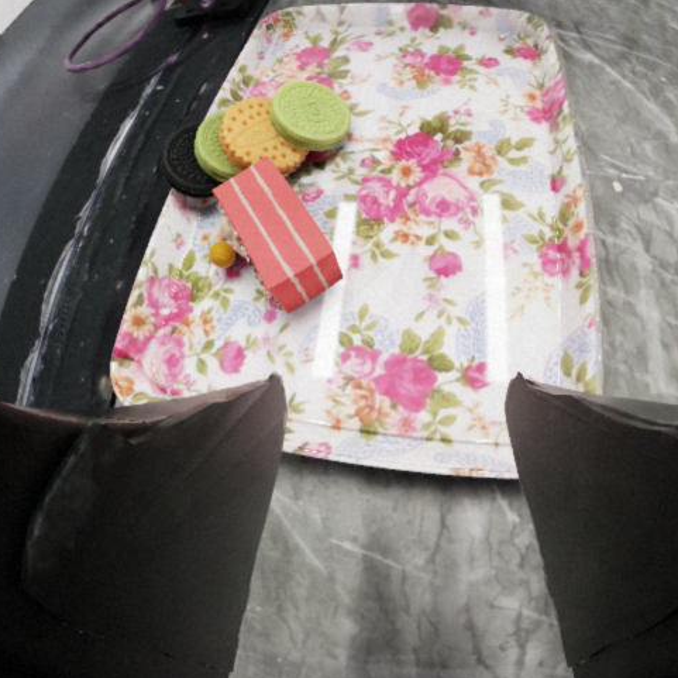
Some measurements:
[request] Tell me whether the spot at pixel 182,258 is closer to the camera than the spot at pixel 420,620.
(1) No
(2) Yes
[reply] (1)
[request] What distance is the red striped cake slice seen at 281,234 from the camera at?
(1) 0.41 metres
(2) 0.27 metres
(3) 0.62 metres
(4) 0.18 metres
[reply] (4)
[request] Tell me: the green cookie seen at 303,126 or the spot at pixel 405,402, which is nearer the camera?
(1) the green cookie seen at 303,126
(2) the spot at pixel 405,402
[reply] (2)
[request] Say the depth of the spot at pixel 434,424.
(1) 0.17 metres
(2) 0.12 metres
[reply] (1)
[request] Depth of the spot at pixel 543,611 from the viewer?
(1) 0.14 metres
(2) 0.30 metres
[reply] (1)
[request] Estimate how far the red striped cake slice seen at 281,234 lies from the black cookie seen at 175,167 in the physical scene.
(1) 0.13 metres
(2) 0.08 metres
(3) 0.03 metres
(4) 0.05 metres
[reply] (2)
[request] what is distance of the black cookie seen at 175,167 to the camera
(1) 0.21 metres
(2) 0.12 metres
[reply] (1)
